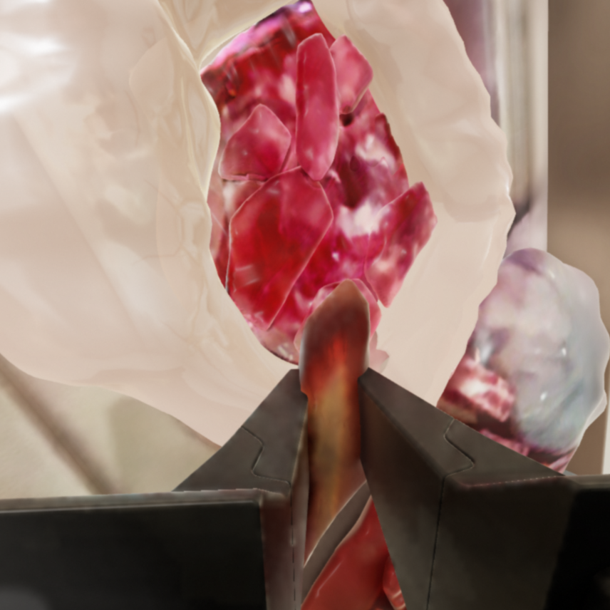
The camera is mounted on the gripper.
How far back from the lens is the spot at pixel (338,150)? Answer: 32.3 centimetres.
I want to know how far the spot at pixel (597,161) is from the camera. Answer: 39.4 centimetres.
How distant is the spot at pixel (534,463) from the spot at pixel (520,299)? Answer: 30.9 centimetres.
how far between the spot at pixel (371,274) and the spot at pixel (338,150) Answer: 9.1 centimetres.
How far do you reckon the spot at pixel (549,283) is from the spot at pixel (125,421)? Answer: 31.6 centimetres.
